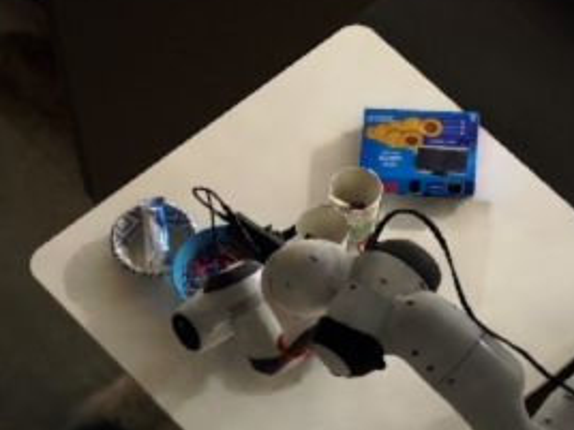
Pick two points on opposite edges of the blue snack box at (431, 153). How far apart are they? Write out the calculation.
Real span ≈ 19.6 cm
Endpoints: (362, 150), (477, 155)
Span in the image = sqrt((477 - 362)^2 + (155 - 150)^2) = 115 px
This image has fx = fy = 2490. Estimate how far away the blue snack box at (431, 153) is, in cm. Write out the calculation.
Depth = focal length * real span / span in the image = 2490 * 19.6 / 115 = 424.4 cm
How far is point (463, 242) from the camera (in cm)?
418.9
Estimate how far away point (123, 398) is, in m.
4.95
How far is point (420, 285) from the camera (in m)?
3.51
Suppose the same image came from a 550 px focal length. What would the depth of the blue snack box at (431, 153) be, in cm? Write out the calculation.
Depth = focal length * real span / span in the image = 550 * 19.6 / 115 = 93.7 cm
